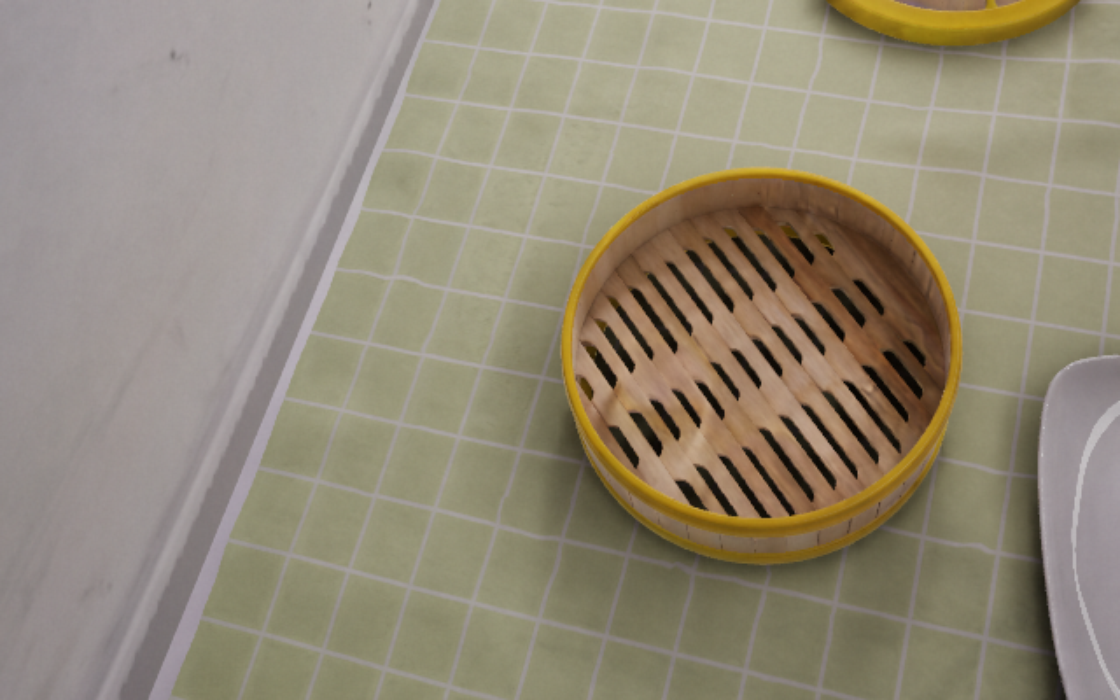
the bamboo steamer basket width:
22.3 centimetres
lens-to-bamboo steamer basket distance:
70.3 centimetres
